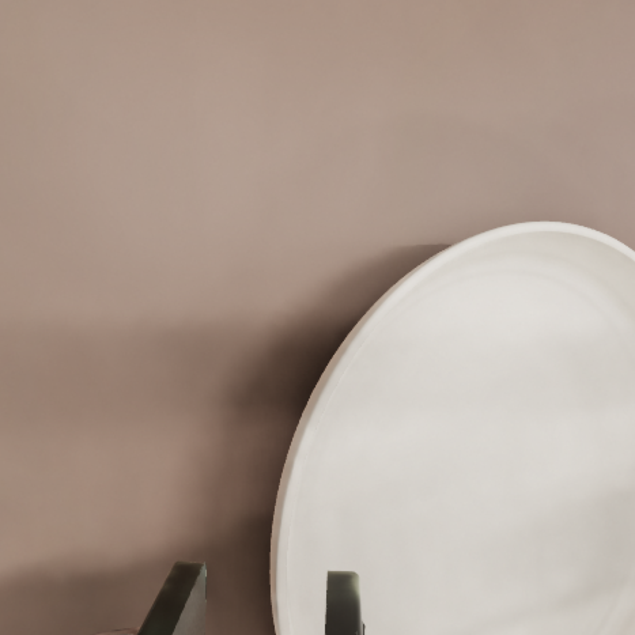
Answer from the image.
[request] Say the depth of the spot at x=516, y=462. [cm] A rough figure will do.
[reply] 25 cm.
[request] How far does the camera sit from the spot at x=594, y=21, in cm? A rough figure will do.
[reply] 27 cm.
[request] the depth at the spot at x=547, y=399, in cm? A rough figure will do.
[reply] 26 cm.
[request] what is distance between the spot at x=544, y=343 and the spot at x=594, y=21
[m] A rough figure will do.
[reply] 0.12 m.
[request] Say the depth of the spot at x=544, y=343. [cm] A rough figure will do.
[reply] 25 cm.
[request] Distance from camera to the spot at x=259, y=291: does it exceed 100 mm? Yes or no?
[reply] Yes.
